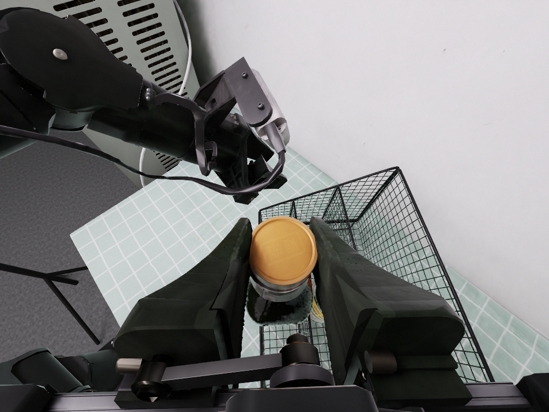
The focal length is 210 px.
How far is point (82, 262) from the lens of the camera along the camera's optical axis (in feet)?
4.08

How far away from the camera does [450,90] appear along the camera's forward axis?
30.1cm

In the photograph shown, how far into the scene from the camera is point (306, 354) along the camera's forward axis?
42 mm

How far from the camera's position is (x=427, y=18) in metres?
0.27

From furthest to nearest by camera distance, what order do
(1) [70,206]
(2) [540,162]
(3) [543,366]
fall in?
(1) [70,206]
(3) [543,366]
(2) [540,162]

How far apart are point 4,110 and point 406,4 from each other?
0.42 m

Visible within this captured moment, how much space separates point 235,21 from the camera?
51.2 cm

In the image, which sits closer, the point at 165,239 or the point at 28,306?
the point at 165,239

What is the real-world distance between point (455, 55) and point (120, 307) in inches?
28.13

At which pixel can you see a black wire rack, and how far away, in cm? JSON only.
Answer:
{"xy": [440, 260], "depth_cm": 26.1}

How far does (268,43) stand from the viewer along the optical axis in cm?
48.1

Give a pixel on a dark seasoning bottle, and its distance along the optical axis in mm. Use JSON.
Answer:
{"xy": [276, 257], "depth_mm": 94}

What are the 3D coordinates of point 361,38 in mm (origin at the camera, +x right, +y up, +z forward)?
(139, 268, 340)

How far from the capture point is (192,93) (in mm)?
654

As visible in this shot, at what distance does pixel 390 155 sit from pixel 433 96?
0.422 ft

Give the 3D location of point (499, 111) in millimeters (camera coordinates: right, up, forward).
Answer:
(293, 123, 277)

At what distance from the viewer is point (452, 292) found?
0.804ft

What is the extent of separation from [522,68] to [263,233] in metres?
0.36

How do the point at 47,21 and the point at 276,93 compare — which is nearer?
the point at 47,21
